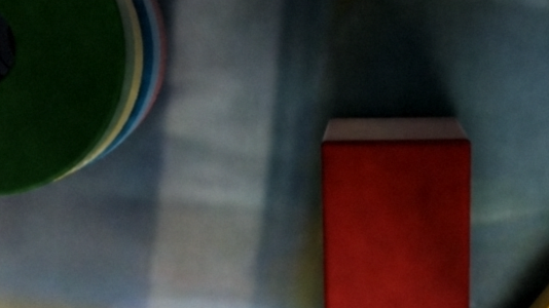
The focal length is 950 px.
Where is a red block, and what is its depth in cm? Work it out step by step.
Location: (381, 253)
Endpoints: (324, 297), (469, 297)
Apparent size = 469 − 324 = 145 px
Real size ≈ 2.4 cm
Depth = focal length × real size / apparent size = 950 × 2.4 / 145 = 15.7 cm
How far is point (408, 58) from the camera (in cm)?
17.0
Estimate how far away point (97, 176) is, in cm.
17.5
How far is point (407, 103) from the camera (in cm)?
17.2
